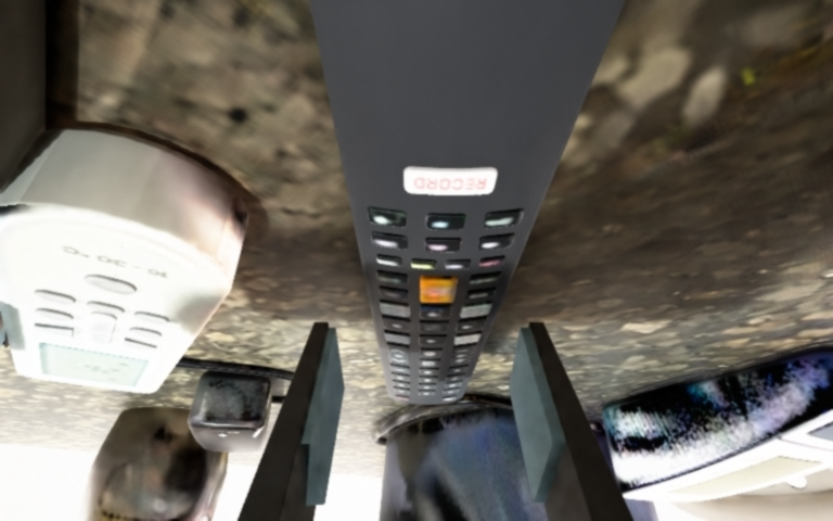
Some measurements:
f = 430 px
Prompt: Which way, and how far, should the hand shift sideways to be centered on the black tube seen at [391, 424]?
[A] left 2.2 centimetres
[B] right 2.2 centimetres
Response: [A] left 2.2 centimetres

Prompt: Along the direction of approach, how far does the white blood pressure monitor seen at [753, 430] lie ahead of the tips? Measure in cm.
Response: 2.1 centimetres

Prompt: hmm, the white blood pressure monitor seen at [753, 430]... left of my hand or right?
[A] right
[B] left
Response: [A] right

Prompt: From the fingertips, how far forward (along the gripper axis) is the point at [226, 304]?
[A] 2.3 centimetres
[B] 3.7 centimetres
Response: [A] 2.3 centimetres

Prompt: With a tolerance of 4 centimetres, is the gripper pointed at the point at [601, 272]?
[A] No
[B] Yes
Response: [A] No

